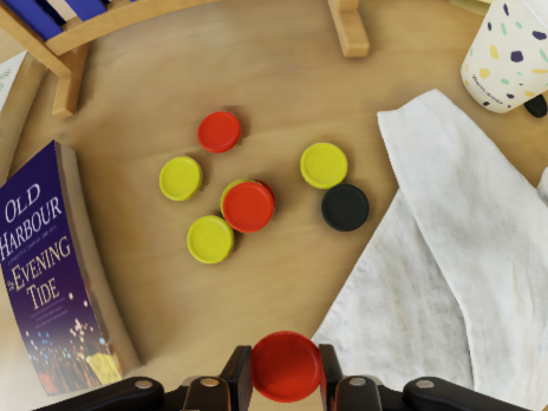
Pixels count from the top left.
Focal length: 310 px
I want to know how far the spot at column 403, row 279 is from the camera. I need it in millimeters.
The camera is 176 mm from the spot at column 403, row 279.
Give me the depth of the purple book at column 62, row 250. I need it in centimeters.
I'd estimate 18.1 cm.
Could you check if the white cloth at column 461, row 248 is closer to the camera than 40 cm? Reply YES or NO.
YES
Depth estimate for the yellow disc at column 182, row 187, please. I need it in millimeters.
That's 207 mm.
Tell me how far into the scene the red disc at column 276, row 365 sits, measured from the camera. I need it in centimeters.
The depth is 11.3 cm.
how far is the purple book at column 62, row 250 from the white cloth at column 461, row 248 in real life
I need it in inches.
It's about 10.6 in.
